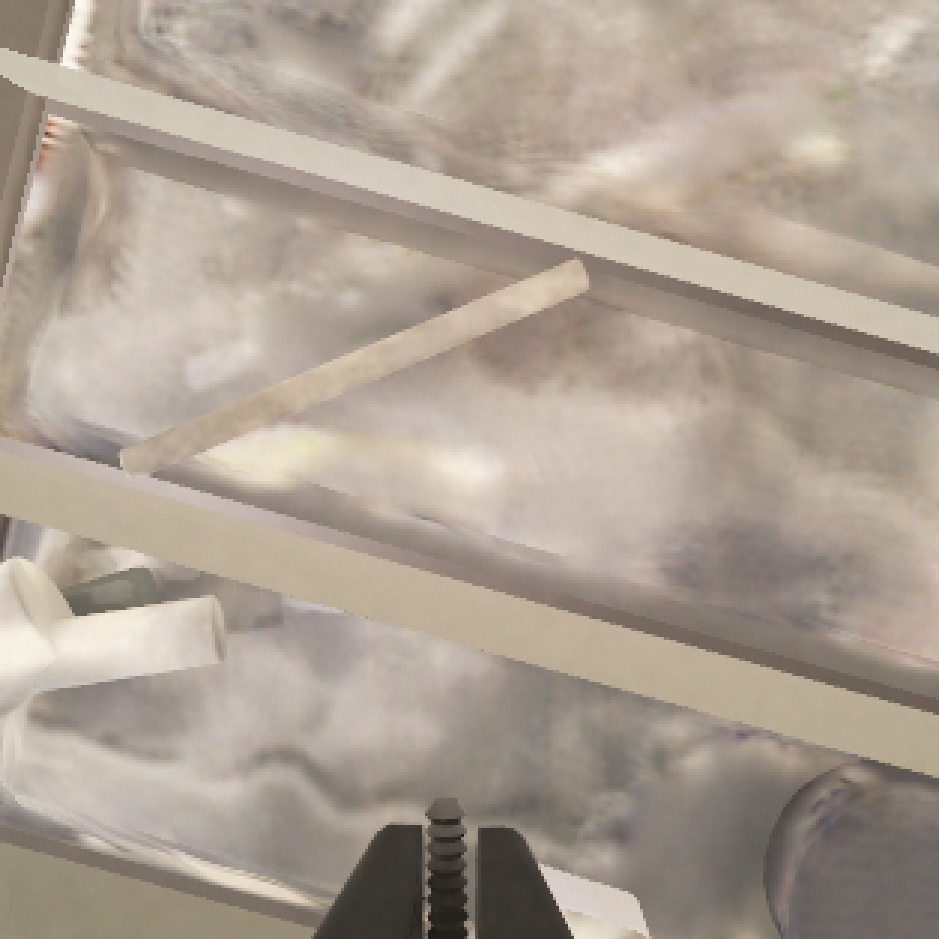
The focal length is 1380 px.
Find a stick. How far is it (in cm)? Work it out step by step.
Pixel: (536, 294)
Edges: (122, 466), (586, 272)
Size in pixels = sqrt((586 - 122)**2 + (466 - 272)**2) = 503 px
True size ~ 5.9 cm
Depth = focal length * true size / size in pixels = 1380 * 5.9 / 503 = 16.2 cm
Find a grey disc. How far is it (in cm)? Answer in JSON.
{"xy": [916, 862], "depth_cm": 15.1}
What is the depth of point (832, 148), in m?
0.164
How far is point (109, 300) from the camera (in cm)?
16.5
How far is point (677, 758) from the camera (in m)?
0.164
